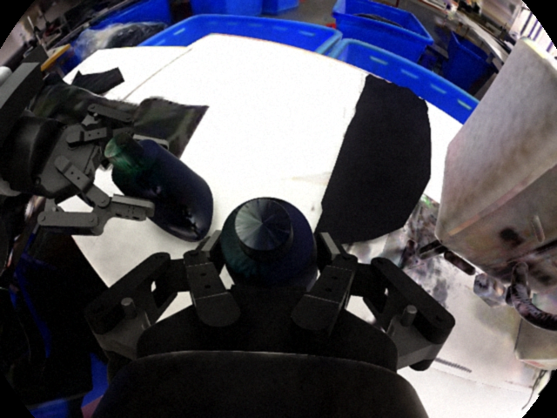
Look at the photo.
Query: What is the depth value of the thread cone seen at x=138, y=176?
Options: 3 in | 2 in | 1 in | 6 in
Result: 6 in
Query: What's the z-distance of the surface at x=145, y=277 from the camera?
Options: 3 in | 2 in
Result: 3 in
Query: Camera distance of the surface at x=293, y=337? Measure in inches. No need to be exact.
Result: 2 in
Query: Give me the range from the camera to the surface at x=92, y=356.
Options: 7 in | 11 in | 4 in | 20 in
Result: 20 in
Query: What's nearer the camera in this picture, the surface at x=61, y=314 or the surface at x=138, y=189?
Options: the surface at x=61, y=314 | the surface at x=138, y=189
Result: the surface at x=138, y=189
Query: What's the z-distance of the surface at x=458, y=93 from the camera?
Options: 28 in | 16 in | 9 in | 5 in
Result: 28 in
